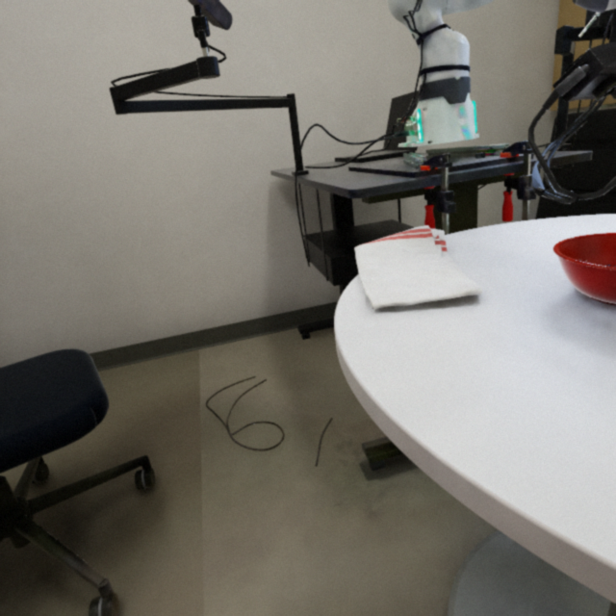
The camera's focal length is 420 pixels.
the surface at (x=415, y=58) camera range: 7 ft
the white towel @ (x=421, y=276) range from camera: 2 ft
the surface at (x=373, y=114) range from camera: 7 ft
d(the white towel @ (x=421, y=276), the surface at (x=602, y=113)): 6 ft
